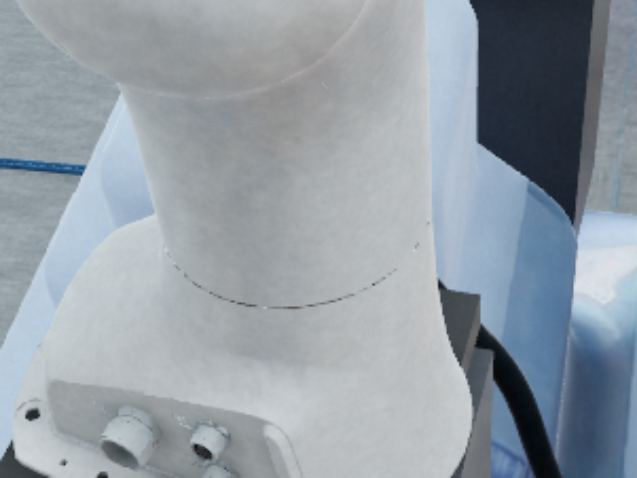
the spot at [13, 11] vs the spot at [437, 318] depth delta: 159.3 cm
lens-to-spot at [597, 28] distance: 99.3 cm
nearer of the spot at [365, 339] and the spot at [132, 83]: the spot at [132, 83]
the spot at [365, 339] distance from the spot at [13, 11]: 177.7 cm
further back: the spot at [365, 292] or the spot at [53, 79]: the spot at [53, 79]
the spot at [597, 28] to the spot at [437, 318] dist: 51.6 cm
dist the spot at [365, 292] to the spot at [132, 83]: 18.2 cm
